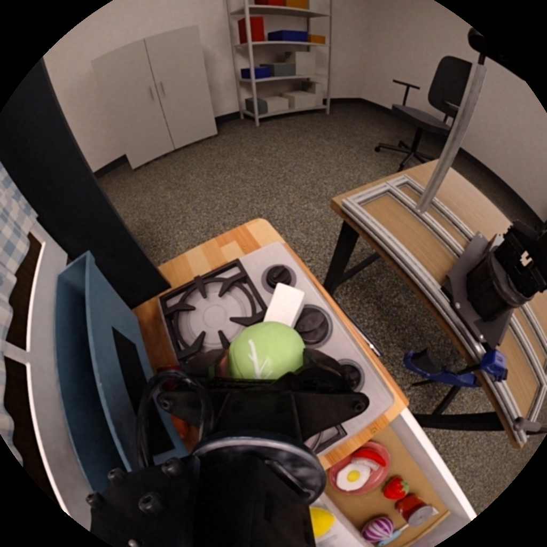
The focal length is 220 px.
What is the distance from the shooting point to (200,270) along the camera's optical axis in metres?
0.336

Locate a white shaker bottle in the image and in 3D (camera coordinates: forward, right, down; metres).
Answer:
(288,299), at (0.240, 0.016, 0.029)

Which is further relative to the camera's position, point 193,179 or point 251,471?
point 193,179

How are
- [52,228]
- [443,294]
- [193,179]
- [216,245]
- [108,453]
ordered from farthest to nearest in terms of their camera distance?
[193,179] → [216,245] → [443,294] → [52,228] → [108,453]

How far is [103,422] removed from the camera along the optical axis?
0.110 meters

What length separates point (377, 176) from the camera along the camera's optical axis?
1.362 metres

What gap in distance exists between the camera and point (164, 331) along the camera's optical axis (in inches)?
11.08

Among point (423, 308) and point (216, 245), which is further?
point (423, 308)

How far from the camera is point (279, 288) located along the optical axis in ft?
0.810

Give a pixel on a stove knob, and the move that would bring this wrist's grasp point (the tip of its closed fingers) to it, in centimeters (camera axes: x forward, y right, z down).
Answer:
[274,275], offset (13.8, 0.7, -6.1)

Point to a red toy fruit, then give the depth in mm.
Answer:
(396,485), 176 mm

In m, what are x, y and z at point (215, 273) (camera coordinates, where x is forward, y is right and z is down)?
(0.308, -0.084, 0.000)

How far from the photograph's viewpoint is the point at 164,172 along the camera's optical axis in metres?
1.544

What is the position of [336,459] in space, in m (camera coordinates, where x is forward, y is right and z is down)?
(0.184, 0.074, 0.218)

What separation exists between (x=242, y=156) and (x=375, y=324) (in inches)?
59.93

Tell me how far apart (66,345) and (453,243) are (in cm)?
56.6

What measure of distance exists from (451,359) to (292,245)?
3.018 ft

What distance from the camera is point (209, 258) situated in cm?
34.7

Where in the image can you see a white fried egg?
(348, 475)

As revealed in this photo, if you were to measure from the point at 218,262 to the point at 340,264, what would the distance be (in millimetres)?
348

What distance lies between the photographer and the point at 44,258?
0.126 metres
